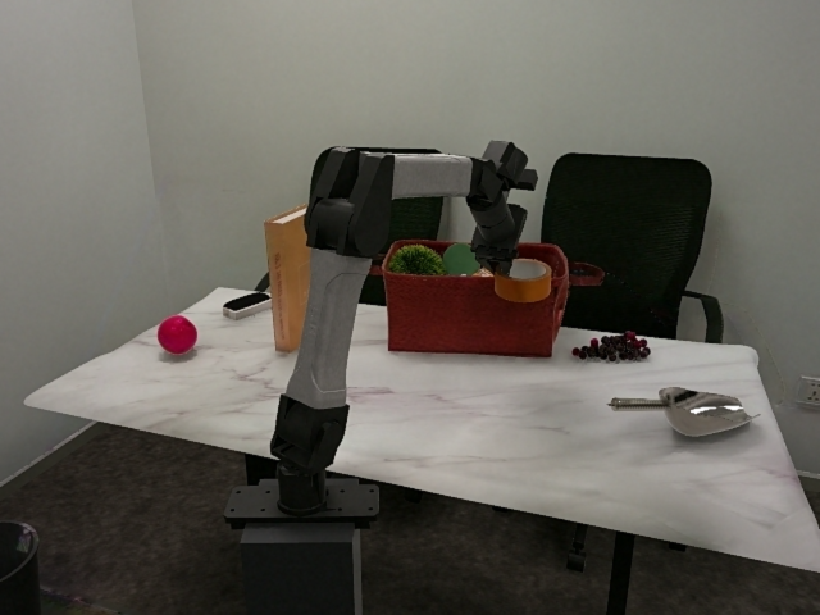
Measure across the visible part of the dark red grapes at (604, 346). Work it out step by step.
Physical size ≈ 14.9 cm
Opposite edges: (572, 348), (646, 344)
Size in pixels = √((646 − 572)² + (348 − 344)²) = 74 px
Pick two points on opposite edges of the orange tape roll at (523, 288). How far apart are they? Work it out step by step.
Physical size ≈ 9.3 cm
Opposite edges: (494, 280), (550, 280)
Size in pixels = 550 − 494 = 56 px
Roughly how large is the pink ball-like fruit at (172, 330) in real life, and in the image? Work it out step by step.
Physical size ≈ 7.4 cm
Opposite edges: (163, 321), (190, 349)
Size in pixels = √((190 − 163)² + (349 − 321)²) = 39 px
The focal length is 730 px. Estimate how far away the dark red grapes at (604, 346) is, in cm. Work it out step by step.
Depth = focal length × physical size / size in pixels = 730 × 14.9 / 74 = 147.0 cm
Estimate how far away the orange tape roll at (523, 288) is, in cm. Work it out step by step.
Depth = focal length × physical size / size in pixels = 730 × 9.3 / 56 = 121.2 cm
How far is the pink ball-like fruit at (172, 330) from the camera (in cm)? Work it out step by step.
Depth = focal length × physical size / size in pixels = 730 × 7.4 / 39 = 138.5 cm
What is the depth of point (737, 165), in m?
2.002
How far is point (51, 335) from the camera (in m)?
2.294
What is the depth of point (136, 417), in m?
1.222
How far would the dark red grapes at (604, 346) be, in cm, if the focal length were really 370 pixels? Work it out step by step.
Depth = focal length × physical size / size in pixels = 370 × 14.9 / 74 = 74.5 cm
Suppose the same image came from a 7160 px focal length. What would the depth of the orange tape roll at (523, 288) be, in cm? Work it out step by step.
Depth = focal length × physical size / size in pixels = 7160 × 9.3 / 56 = 1189.1 cm
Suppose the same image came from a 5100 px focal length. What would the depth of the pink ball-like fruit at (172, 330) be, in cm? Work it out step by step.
Depth = focal length × physical size / size in pixels = 5100 × 7.4 / 39 = 967.7 cm
